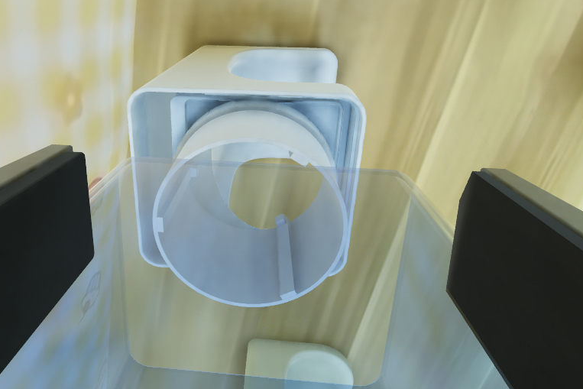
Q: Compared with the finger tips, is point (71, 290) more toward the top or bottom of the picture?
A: Bottom
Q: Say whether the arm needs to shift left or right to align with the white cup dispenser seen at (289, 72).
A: Right
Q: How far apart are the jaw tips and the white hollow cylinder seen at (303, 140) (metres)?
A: 0.098 metres
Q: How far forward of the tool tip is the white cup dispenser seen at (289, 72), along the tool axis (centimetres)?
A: 29.9 centimetres
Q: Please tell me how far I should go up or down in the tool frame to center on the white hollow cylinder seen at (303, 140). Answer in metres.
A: Down: 0.011 metres
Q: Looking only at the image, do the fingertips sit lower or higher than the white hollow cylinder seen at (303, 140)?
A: Lower
